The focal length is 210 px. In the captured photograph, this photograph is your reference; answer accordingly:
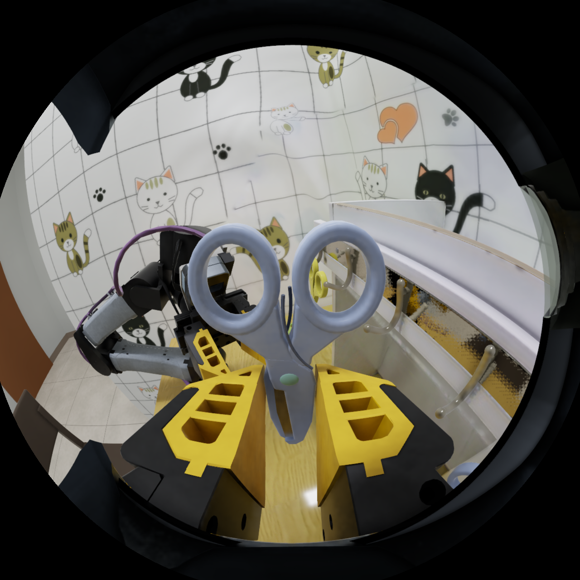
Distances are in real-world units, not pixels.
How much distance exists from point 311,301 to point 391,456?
0.158 ft

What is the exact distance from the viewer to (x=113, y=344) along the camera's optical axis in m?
0.34

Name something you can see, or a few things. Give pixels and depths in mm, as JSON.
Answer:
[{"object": "blue scissors", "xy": [292, 360], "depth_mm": 74}]

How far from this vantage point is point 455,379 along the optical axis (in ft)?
0.32

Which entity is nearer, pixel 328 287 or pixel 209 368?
pixel 209 368

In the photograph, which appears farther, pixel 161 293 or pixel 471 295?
pixel 161 293

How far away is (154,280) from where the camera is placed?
0.27 meters

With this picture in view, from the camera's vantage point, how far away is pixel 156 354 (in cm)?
34.7

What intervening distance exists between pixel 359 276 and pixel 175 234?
229 millimetres

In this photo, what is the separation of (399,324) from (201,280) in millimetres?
151

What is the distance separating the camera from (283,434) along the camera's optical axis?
10.8 cm

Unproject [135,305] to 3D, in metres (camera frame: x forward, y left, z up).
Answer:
(0.264, 0.240, -0.024)

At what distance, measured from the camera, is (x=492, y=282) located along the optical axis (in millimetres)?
75

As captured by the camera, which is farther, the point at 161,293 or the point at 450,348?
the point at 161,293

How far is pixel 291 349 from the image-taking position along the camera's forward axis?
0.237 ft

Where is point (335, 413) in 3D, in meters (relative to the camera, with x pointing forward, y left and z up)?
(0.048, -0.012, -0.033)

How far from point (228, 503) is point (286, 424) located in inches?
3.19

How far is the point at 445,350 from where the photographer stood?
103 millimetres
